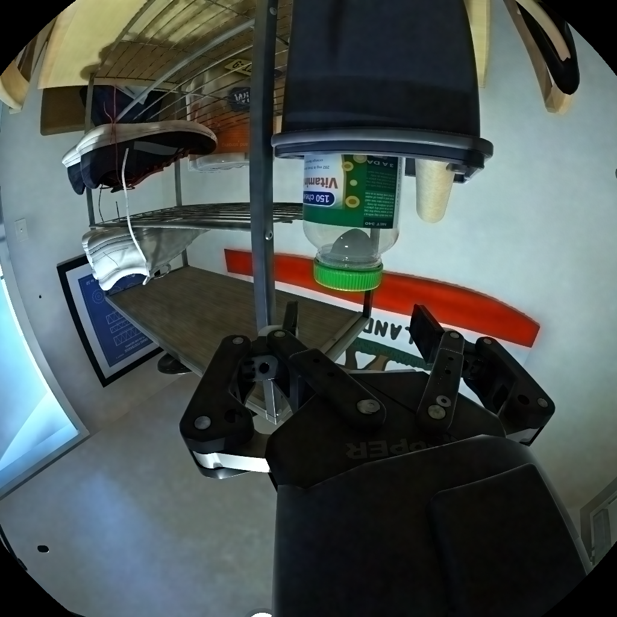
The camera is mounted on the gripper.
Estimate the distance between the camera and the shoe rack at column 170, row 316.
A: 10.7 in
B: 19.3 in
B
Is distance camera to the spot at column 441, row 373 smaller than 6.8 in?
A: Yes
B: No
A
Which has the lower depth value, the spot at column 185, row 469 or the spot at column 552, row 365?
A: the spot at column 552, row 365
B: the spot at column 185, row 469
A
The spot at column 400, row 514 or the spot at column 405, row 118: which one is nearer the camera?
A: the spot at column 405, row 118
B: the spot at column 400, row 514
B
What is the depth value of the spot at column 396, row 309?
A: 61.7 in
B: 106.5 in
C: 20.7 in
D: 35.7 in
D
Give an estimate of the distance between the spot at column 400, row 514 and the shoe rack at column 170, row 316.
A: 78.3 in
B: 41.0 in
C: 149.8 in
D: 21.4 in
D
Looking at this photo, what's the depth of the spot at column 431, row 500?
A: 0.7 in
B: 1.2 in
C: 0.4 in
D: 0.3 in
B
